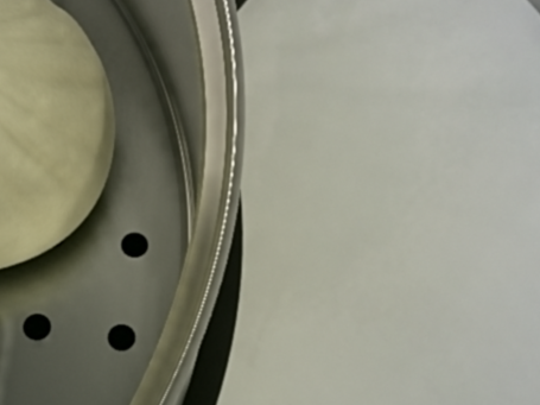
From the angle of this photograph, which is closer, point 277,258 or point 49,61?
point 49,61

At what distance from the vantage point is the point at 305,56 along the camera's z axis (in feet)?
1.781

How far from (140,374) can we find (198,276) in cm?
7.0

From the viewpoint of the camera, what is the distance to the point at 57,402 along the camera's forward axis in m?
0.338

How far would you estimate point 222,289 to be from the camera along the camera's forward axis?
34.7cm

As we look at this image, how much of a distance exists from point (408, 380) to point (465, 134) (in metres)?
0.098

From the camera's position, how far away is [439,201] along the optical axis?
20.55 inches

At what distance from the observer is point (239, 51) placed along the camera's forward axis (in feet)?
0.966

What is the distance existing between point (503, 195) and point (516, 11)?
0.078 meters

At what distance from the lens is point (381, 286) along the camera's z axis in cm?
50.7

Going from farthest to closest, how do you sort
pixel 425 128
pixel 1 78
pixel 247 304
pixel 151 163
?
pixel 425 128
pixel 247 304
pixel 151 163
pixel 1 78

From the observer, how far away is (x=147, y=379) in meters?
0.273

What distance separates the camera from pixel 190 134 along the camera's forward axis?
0.364 m

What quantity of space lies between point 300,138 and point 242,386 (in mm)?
98

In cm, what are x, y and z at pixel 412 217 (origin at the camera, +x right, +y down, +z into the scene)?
(5.2, 0.6, 51.9)

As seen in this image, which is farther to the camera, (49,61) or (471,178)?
(471,178)

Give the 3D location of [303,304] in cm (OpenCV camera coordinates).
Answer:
(1.2, 3.6, 50.3)

